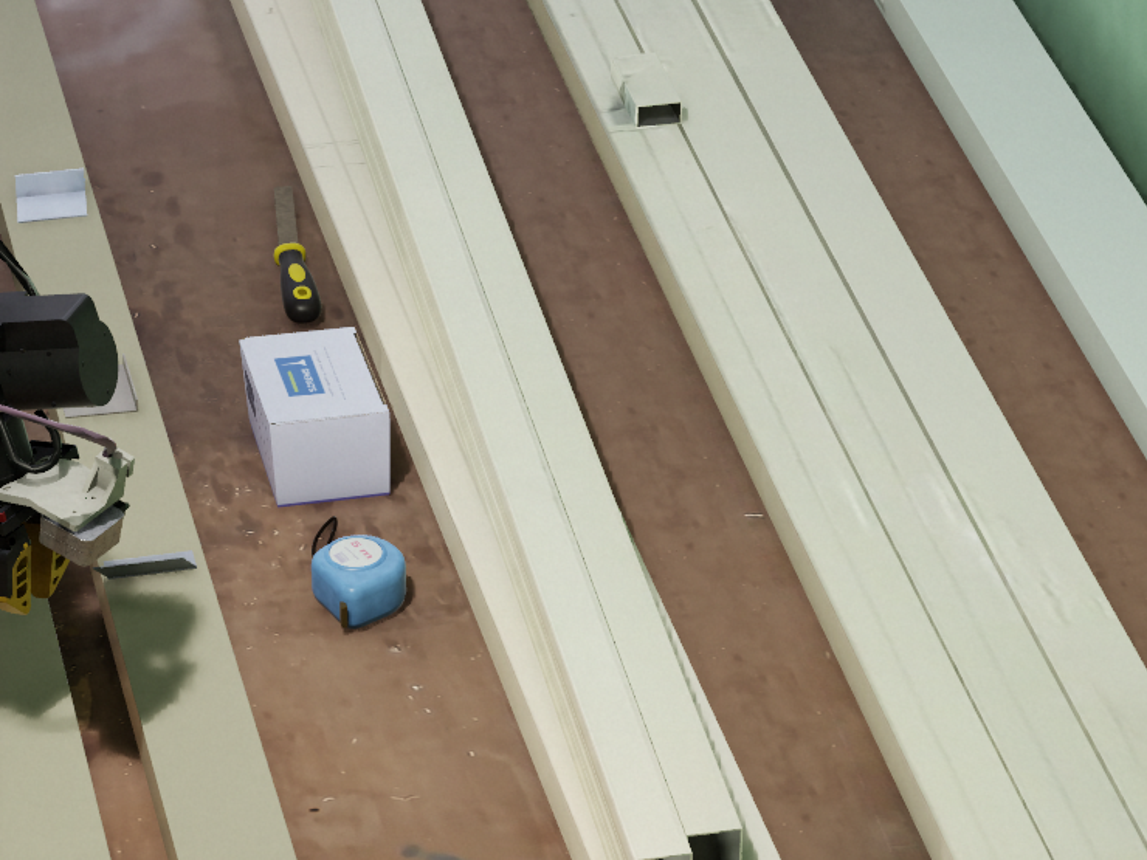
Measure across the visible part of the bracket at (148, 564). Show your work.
Real size ≈ 7.5 cm
Edges: (96, 571), (194, 559)
Apparent size = √((194 - 96)² + (571 - 559)²) = 99 px
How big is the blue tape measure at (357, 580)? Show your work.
Real size ≈ 7.2 cm
Edges: (313, 559), (402, 602)
Apparent size = √((402 - 313)² + (602 - 559)²) = 99 px
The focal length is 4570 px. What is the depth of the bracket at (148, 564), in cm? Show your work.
Distance from the camera = focal length · real size / apparent size = 4570 · 7.5 / 99 = 346.2 cm
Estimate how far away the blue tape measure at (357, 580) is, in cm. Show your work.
Distance from the camera = focal length · real size / apparent size = 4570 · 7.2 / 99 = 332.4 cm
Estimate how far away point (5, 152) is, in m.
3.803
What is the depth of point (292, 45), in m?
3.983
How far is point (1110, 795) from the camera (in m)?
3.100
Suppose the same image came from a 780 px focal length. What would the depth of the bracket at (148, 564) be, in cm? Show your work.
Distance from the camera = focal length · real size / apparent size = 780 · 7.5 / 99 = 59.1 cm
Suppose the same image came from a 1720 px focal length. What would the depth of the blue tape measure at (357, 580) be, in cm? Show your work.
Distance from the camera = focal length · real size / apparent size = 1720 · 7.2 / 99 = 125.1 cm
